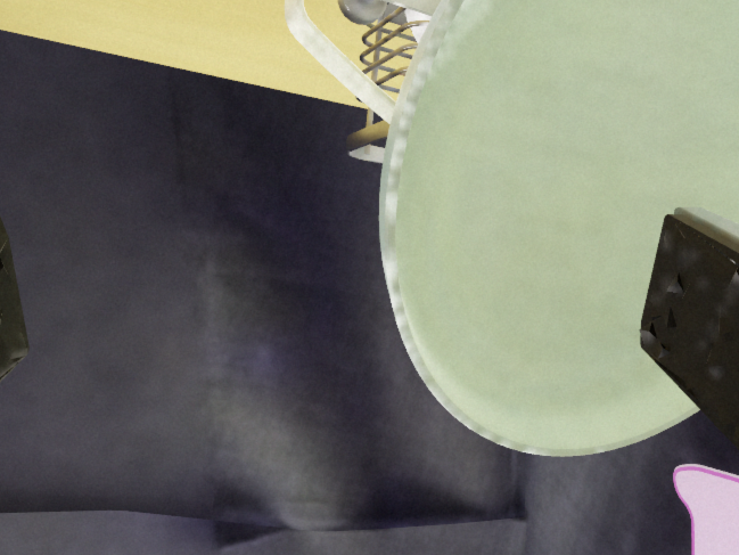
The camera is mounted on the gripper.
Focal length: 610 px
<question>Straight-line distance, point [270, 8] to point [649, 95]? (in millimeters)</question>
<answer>I get 272 mm.</answer>
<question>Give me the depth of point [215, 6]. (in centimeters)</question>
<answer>Looks like 40.7 cm.</answer>
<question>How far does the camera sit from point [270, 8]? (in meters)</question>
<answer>Roughly 0.402 m from the viewpoint.</answer>
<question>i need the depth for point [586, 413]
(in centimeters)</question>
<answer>About 25.2 cm from the camera.</answer>
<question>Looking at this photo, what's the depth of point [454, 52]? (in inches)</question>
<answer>Maybe 7.1 in.</answer>
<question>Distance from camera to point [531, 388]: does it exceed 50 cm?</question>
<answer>Nope</answer>
